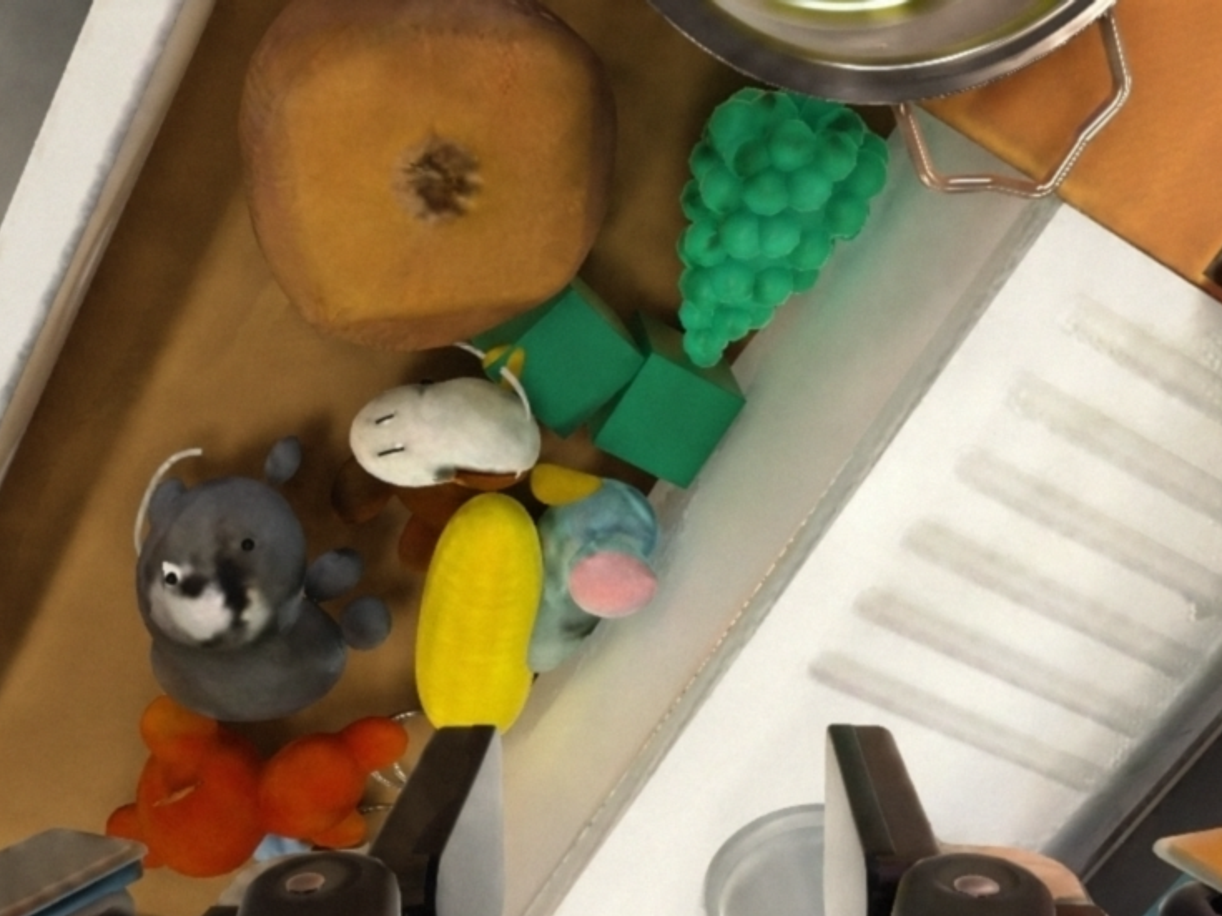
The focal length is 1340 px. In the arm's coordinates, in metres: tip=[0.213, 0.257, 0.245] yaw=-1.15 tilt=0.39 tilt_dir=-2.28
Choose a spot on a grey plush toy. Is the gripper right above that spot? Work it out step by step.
Grey plush toy: at (235, 617)
Going straight down, the gripper lands at: (555, 289)
Gap right in the image ~ -0.077 m
Gap up in the image ~ -0.073 m
Image right, in the arm's axes = (cos(yaw), sin(yaw)) = (cos(-1.15), sin(-1.15)) = (0.408, -0.913)
Image up, in the arm's axes = (-sin(yaw), cos(yaw)) = (0.913, 0.408)
Move = gap right * image right + gap up * image up = -0.077 * (0.408, -0.913) + (-0.073) * (0.913, 0.408) = (-0.098, 0.041) m
Goal = tip + move = (0.213, 0.257) + (-0.098, 0.041) = (0.115, 0.298) m
Distance to move = sqrt((-0.098)**2 + 0.041**2) = 0.106 m
Lined up (within 0.02 m)? 0.106 >= 0.02, so no
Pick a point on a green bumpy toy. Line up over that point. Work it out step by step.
Green bumpy toy: at (747, 236)
Going straight down, the gripper lands at: (555, 289)
Gap right in the image ~ 0.046 m
Gap up in the image ~ 0.002 m
Image right, in the arm's axes = (cos(yaw), sin(yaw)) = (cos(-1.15), sin(-1.15)) = (0.408, -0.913)
Image up, in the arm's axes = (-sin(yaw), cos(yaw)) = (0.913, 0.408)
Move = gap right * image right + gap up * image up = 0.046 * (0.408, -0.913) + 0.002 * (0.913, 0.408) = (0.021, -0.041) m
Goal = tip + move = (0.213, 0.257) + (0.021, -0.041) = (0.234, 0.216) m
Distance to move = sqrt(0.021**2 + (-0.041)**2) = 0.046 m
Lined up before moving (within 0.02 m)? 0.046 >= 0.02, so no
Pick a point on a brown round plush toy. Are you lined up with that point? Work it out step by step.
Brown round plush toy: at (464, 153)
Going straight down, the gripper lands at: (555, 289)
Gap right in the image ~ -0.016 m
Gap up in the image ~ 0.032 m
Image right, in the arm's axes = (cos(yaw), sin(yaw)) = (cos(-1.15), sin(-1.15)) = (0.408, -0.913)
Image up, in the arm's axes = (-sin(yaw), cos(yaw)) = (0.913, 0.408)
Move = gap right * image right + gap up * image up = -0.016 * (0.408, -0.913) + 0.032 * (0.913, 0.408) = (0.023, 0.028) m
Goal = tip + move = (0.213, 0.257) + (0.023, 0.028) = (0.236, 0.285) m
Distance to move = sqrt(0.023**2 + 0.028**2) = 0.036 m
Lined up (within 0.02 m)? 0.036 >= 0.02, so no
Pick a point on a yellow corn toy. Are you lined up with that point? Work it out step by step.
Yellow corn toy: at (487, 680)
Going straight down, the gripper lands at: (555, 289)
Gap right in the image ~ -0.022 m
Gap up in the image ~ -0.116 m
Image right, in the arm's axes = (cos(yaw), sin(yaw)) = (cos(-1.15), sin(-1.15)) = (0.408, -0.913)
Image up, in the arm's axes = (-sin(yaw), cos(yaw)) = (0.913, 0.408)
Move = gap right * image right + gap up * image up = -0.022 * (0.408, -0.913) + (-0.116) * (0.913, 0.408) = (-0.115, -0.027) m
Goal = tip + move = (0.213, 0.257) + (-0.115, -0.027) = (0.098, 0.230) m
Distance to move = sqrt((-0.115)**2 + (-0.027)**2) = 0.118 m
Lined up (within 0.02 m)? 0.118 >= 0.02, so no
